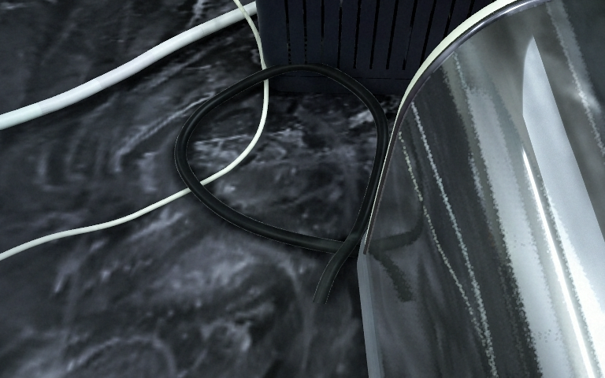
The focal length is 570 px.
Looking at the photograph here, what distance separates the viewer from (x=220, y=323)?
11.20 inches

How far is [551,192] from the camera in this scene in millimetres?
129

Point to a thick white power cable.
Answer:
(189, 34)

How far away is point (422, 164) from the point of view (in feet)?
0.567

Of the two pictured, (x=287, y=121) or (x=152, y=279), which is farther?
(x=287, y=121)

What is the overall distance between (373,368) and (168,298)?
0.113 m

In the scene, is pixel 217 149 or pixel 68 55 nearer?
pixel 217 149

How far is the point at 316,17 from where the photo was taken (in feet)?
1.042

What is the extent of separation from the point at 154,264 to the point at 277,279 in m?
0.066

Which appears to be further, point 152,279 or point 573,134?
point 152,279

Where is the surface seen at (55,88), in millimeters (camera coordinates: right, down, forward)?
(-165, -67, 380)

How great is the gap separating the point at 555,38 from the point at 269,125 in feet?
0.742

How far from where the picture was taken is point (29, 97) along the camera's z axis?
0.376 m

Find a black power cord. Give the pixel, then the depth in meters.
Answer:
(329,274), 0.276 meters

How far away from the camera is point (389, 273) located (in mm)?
215

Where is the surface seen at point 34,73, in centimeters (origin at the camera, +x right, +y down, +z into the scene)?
(-18.3, -7.9, 38.8)

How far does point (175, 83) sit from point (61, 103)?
0.237 ft

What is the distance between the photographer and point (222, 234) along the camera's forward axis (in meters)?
0.313

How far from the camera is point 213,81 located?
380 mm
